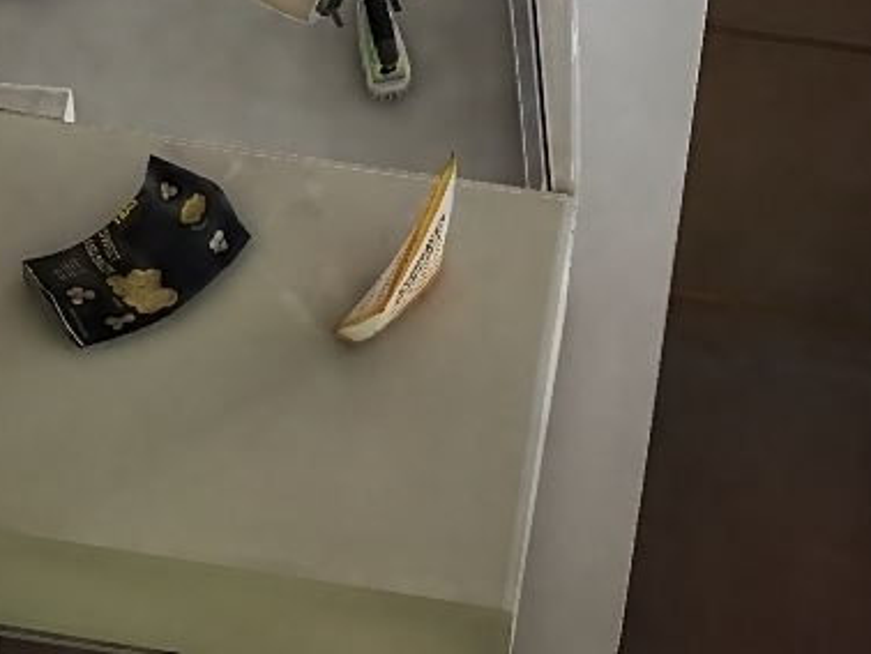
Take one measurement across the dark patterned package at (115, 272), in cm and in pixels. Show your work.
True span ≈ 17.5 cm
Edges: (55, 323), (218, 187)
Span in pixels = √((218 - 55)² + (323 - 187)²) = 212 px
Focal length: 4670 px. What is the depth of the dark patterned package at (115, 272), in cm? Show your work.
Depth = focal length × true span / span in pixels = 4670 × 17.5 / 212 = 385.5 cm
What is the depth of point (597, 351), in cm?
413.4
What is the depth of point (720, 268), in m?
4.949
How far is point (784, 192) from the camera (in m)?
4.976
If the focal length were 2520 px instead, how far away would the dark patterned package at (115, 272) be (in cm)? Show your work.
Depth = focal length × true span / span in pixels = 2520 × 17.5 / 212 = 208.0 cm
